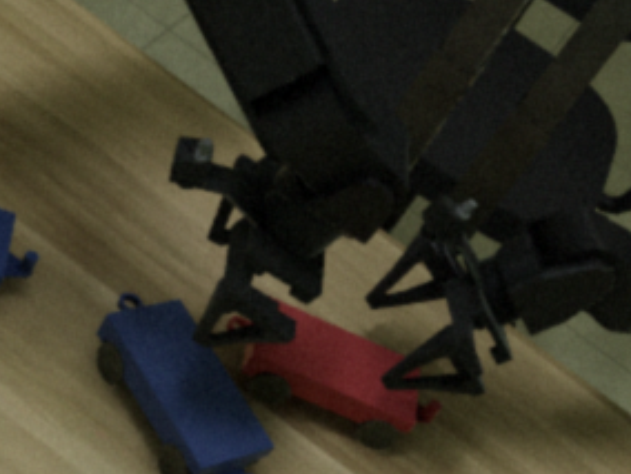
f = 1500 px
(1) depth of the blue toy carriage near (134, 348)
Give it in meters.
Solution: 1.14m
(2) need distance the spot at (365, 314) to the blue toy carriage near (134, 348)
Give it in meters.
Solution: 0.29m
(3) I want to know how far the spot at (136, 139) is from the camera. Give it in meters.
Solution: 1.38m
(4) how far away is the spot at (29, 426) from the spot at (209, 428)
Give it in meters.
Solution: 0.13m
